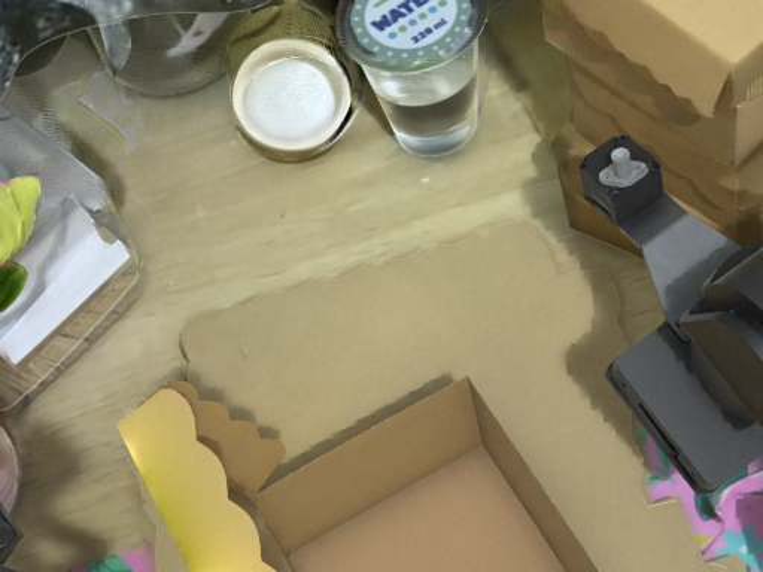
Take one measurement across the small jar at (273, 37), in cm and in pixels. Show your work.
Physical size ≈ 5.9 cm
Edges: (226, 51), (326, 22)
Size in pixels = √((326 − 226)² + (51 − 22)²) = 104 px
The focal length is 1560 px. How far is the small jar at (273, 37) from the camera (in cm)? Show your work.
Depth = focal length × physical size ÷ size in pixels = 1560 × 5.9 ÷ 104 = 88.5 cm
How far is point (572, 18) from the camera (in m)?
0.651
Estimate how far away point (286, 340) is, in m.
0.812
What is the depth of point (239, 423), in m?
0.643
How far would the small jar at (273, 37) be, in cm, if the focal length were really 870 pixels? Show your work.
Depth = focal length × physical size ÷ size in pixels = 870 × 5.9 ÷ 104 = 49.4 cm
